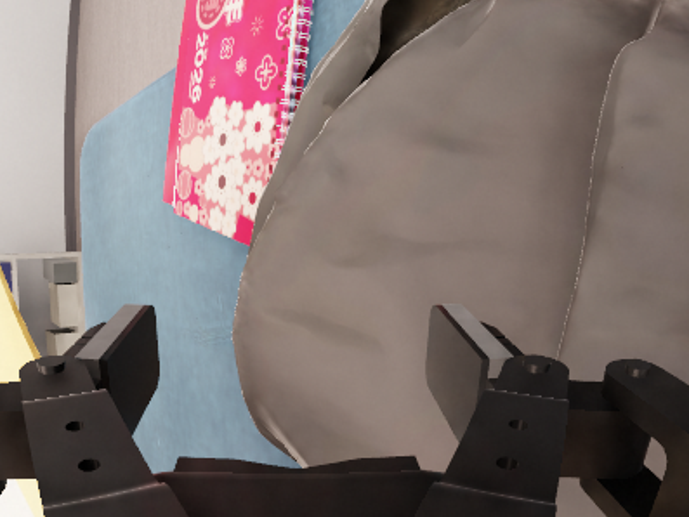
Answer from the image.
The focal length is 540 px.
The red spiral calendar @ <242, 19> and the surface at <4, 301> are 10 in apart.
From the camera's viewpoint, the farther of the red spiral calendar @ <242, 19> and the surface at <188, 108> is the surface at <188, 108>.
Measured from the camera, the closer of the surface at <4, 301> and the surface at <52, 384> is the surface at <52, 384>.
The distance from the camera to the surface at <295, 273> is 9 in.
The depth of the surface at <672, 217> exceeds that of the surface at <637, 399> by 3 in.
The surface at <367, 498> lies at roughly 2 in from the camera.
